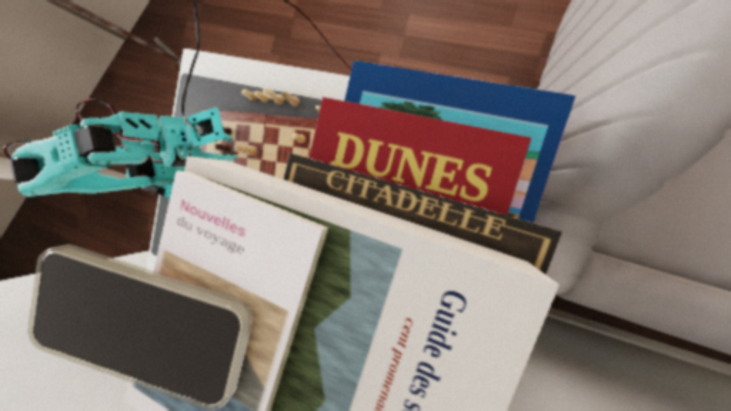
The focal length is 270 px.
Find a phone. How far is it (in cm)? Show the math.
Pixel: (140, 306)
Opposite edges: (33, 292), (242, 360)
Apparent span = sqrt((242 - 33)**2 + (360 - 292)**2) = 220 px
Real span ~ 13.9 cm
Depth = focal length * real span / apparent span = 270 * 13.9 / 220 = 17.1 cm
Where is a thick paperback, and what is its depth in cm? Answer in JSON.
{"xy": [441, 341], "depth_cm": 14.7}
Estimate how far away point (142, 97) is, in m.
1.539
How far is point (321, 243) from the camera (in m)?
0.158
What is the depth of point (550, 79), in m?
0.724
